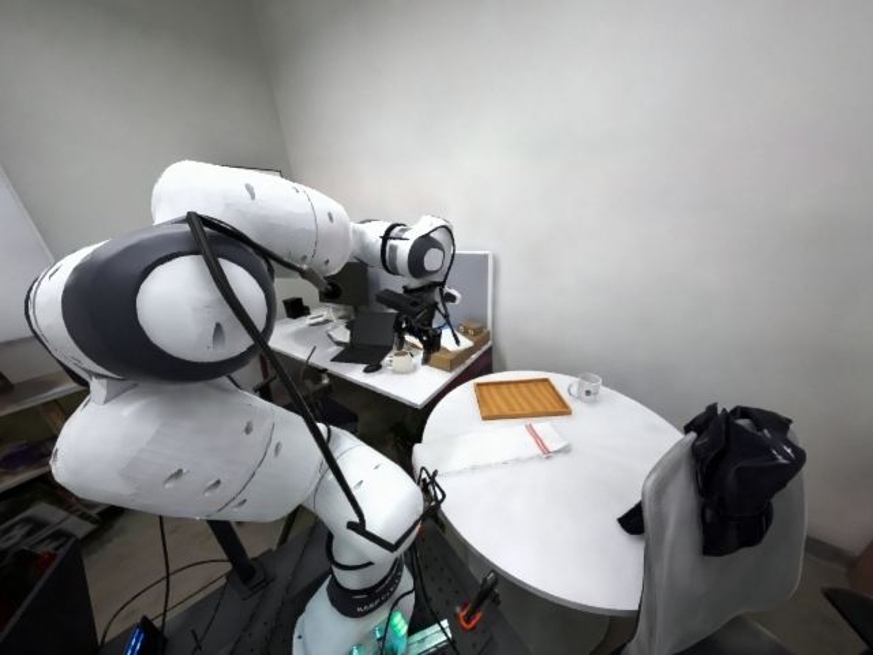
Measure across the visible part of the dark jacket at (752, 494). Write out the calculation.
Real size: about 27.3 cm
Edge pixels: (739, 405), (760, 544)
Size in the image = sqrt((760 - 739)^2 + (544 - 405)^2) = 141 px
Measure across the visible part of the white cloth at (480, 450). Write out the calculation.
Real size: about 52.3 cm
Edge pixels: (412, 464), (558, 436)
Size in the image = sqrt((558 - 412)^2 + (464 - 436)^2) = 149 px
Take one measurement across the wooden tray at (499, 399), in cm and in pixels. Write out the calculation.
Real size: about 33.0 cm
Edge pixels: (480, 400), (556, 395)
Size in the image = sqrt((556 - 480)^2 + (400 - 395)^2) = 76 px
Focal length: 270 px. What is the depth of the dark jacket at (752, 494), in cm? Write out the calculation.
Depth = focal length * real size / size in the image = 270 * 27.3 / 141 = 52.3 cm
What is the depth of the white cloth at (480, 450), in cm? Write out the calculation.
Depth = focal length * real size / size in the image = 270 * 52.3 / 149 = 94.8 cm
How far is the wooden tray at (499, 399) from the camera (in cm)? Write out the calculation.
Depth = focal length * real size / size in the image = 270 * 33.0 / 76 = 117.2 cm
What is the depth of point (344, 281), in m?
2.07
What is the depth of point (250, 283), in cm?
19.1
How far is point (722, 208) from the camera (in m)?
1.00
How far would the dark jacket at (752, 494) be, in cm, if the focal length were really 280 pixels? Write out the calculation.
Depth = focal length * real size / size in the image = 280 * 27.3 / 141 = 54.2 cm
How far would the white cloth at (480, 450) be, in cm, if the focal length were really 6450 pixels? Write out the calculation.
Depth = focal length * real size / size in the image = 6450 * 52.3 / 149 = 2264.0 cm
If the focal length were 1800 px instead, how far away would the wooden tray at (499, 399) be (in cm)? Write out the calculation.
Depth = focal length * real size / size in the image = 1800 * 33.0 / 76 = 781.6 cm
